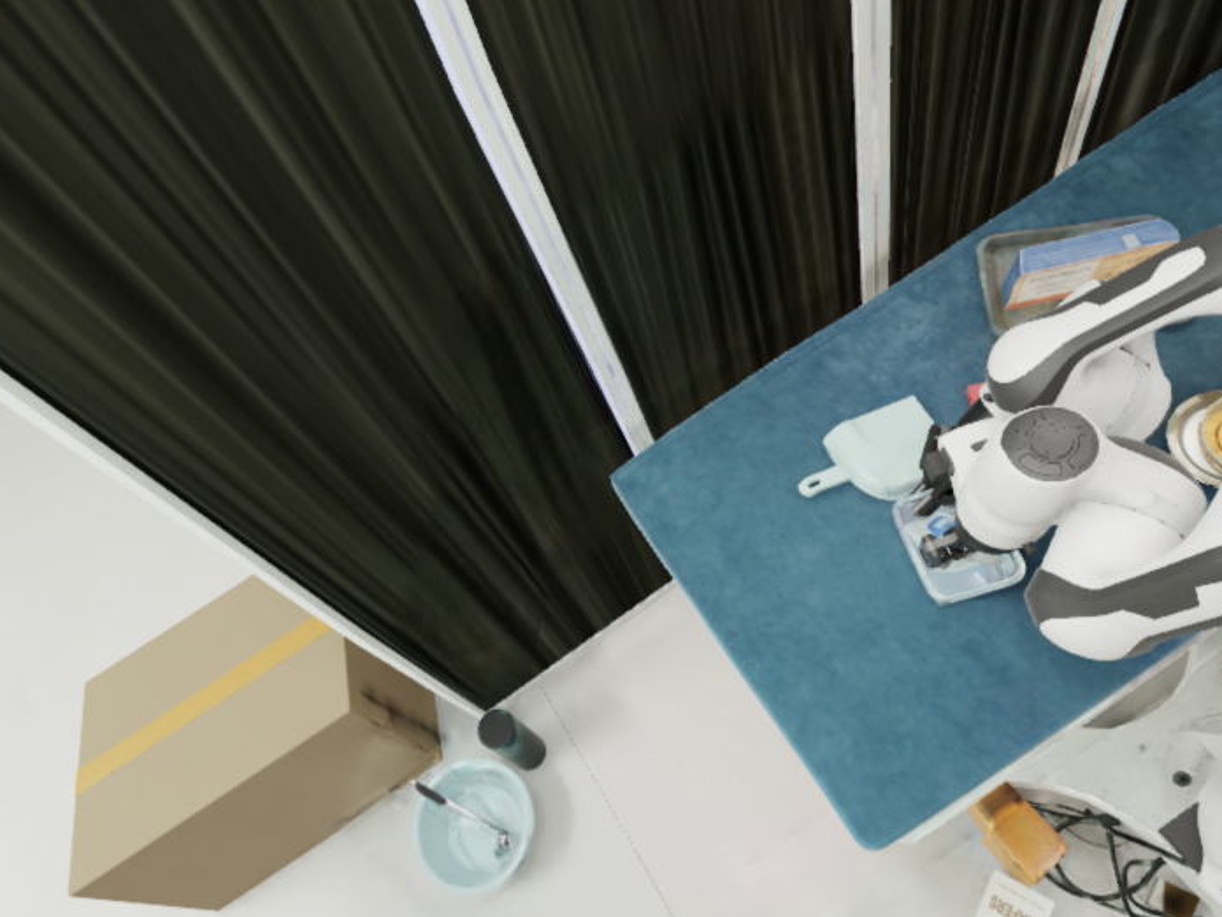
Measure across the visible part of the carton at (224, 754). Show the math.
Actual span ≈ 55.0 cm
Opposite edges: (149, 641), (294, 859)
Apparent span = √((294 - 149)² + (859 - 641)²) = 262 px
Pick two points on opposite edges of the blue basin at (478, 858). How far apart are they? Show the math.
Actual span ≈ 25.2 cm
Opposite edges: (412, 826), (535, 826)
Apparent span = 535 - 412 = 123 px
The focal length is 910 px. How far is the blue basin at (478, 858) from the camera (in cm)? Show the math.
Depth = focal length × actual span / apparent span = 910 × 25.2 / 123 = 186.4 cm
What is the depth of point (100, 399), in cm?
85.3
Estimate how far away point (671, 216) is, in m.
1.166
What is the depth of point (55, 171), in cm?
70.0
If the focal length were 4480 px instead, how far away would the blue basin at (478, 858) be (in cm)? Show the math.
Depth = focal length × actual span / apparent span = 4480 × 25.2 / 123 = 917.9 cm
